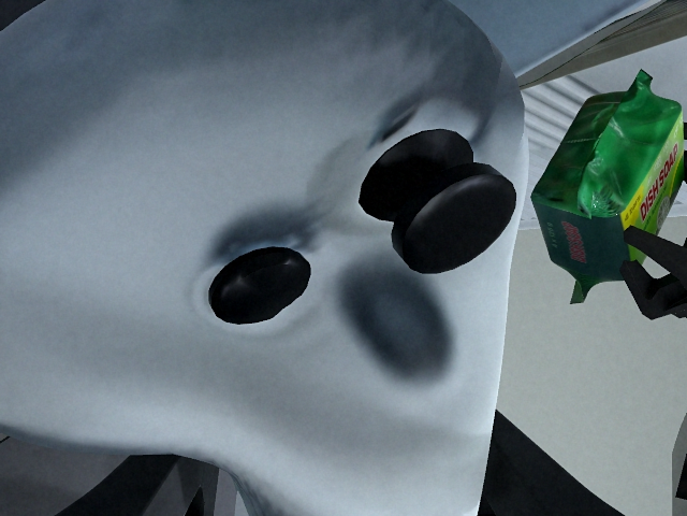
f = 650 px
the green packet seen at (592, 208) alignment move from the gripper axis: Right by 153 mm; down by 85 mm.
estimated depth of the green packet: 387 mm.
